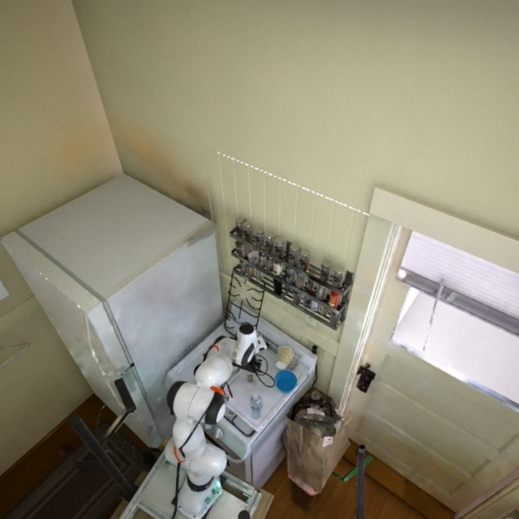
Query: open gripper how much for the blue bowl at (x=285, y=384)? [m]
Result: 0.12 meters
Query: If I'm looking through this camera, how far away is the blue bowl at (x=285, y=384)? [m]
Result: Looks like 2.09 meters.
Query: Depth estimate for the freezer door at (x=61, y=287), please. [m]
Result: Maybe 1.67 meters.
